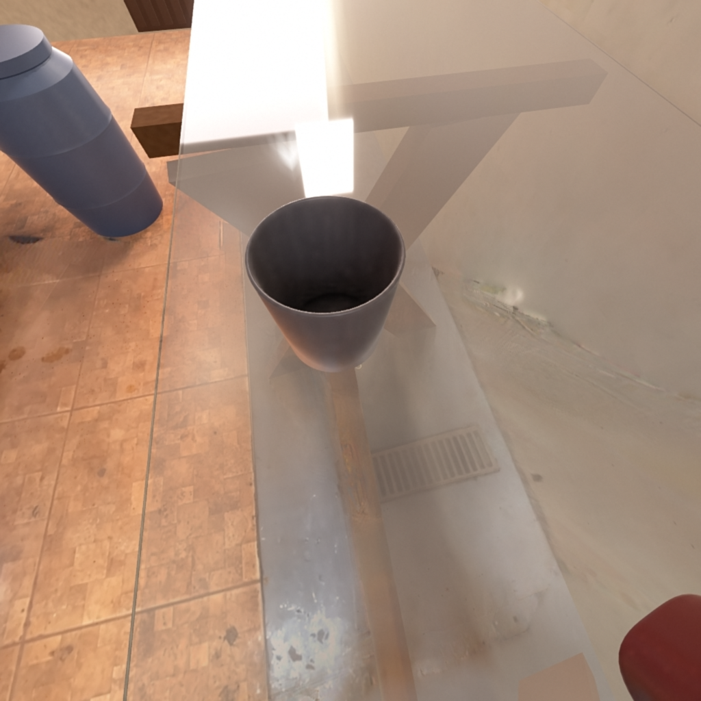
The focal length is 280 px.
Is the point at <333, 285> more in the foreground than the dark grey cup at <328, 250>? Return a boolean. -> false
Is the point at <247, 262> more in the foreground than the point at <337, 253>? Return a boolean. -> true
Tell me the distance between the camera and the point at <685, 626>. Give it in centimetres. Leave out the unit. -> 13.9
Checking: how far is the point at <654, 626> from my camera right now? Give it in centimetres. Leave out the unit. -> 14.7
Estimate the true distance between the point at <247, 262> and the dark grey cup at <328, 250>. Give it in centimetres. Leave out the unit. -> 7.2
